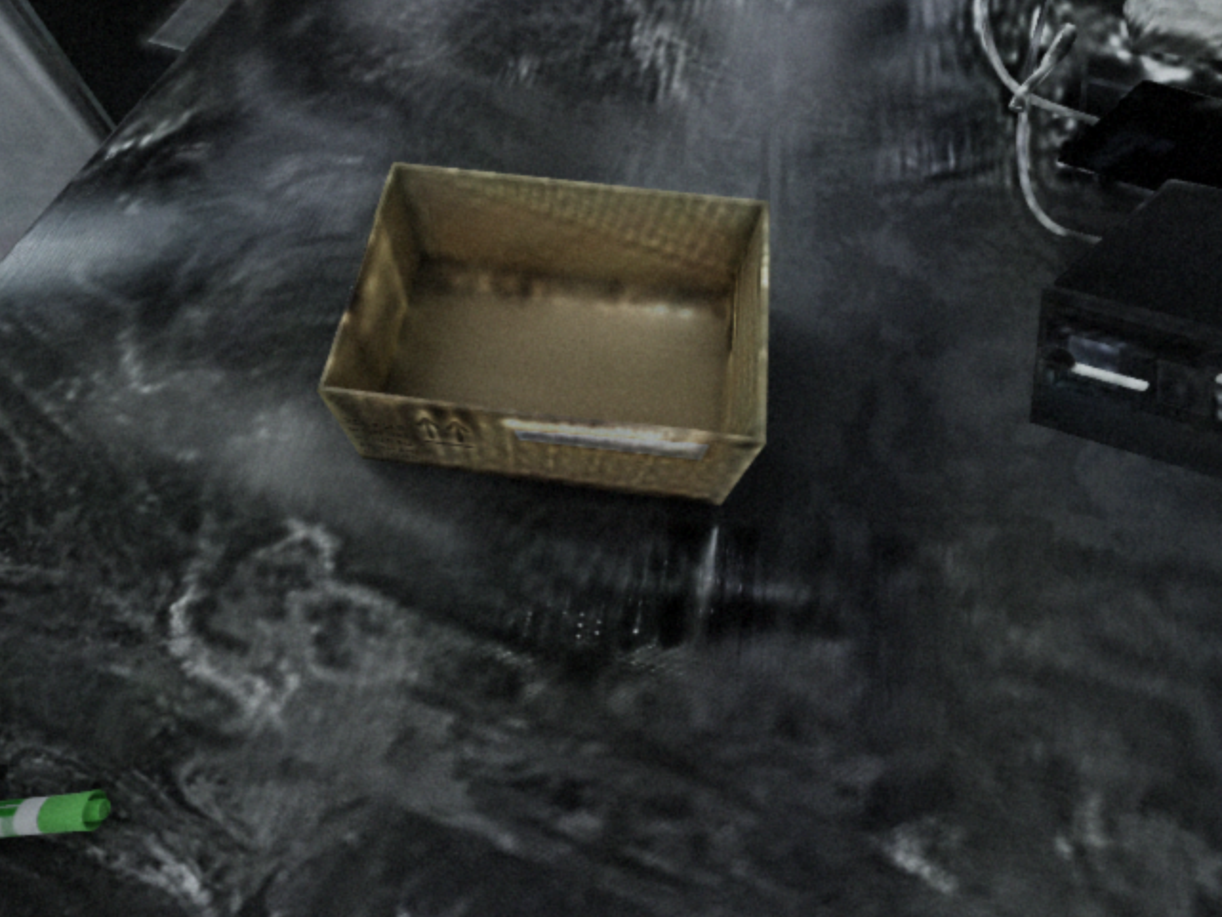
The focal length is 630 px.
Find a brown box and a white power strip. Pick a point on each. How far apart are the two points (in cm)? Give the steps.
Brown box: at (534, 342), depth: about 42.9 cm
White power strip: at (1201, 21), depth: about 51.7 cm
Difference across the image: about 61.5 cm
Depth difference = 51.7 - 42.9 = 8.8 cm
Total distance = sqrt(difference across the image^2 + depth difference^2) = sqrt(61.5^2 + 8.8^2) = 62.1 cm
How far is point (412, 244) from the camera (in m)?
0.43
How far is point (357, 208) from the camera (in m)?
0.48
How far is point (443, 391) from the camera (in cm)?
41.4
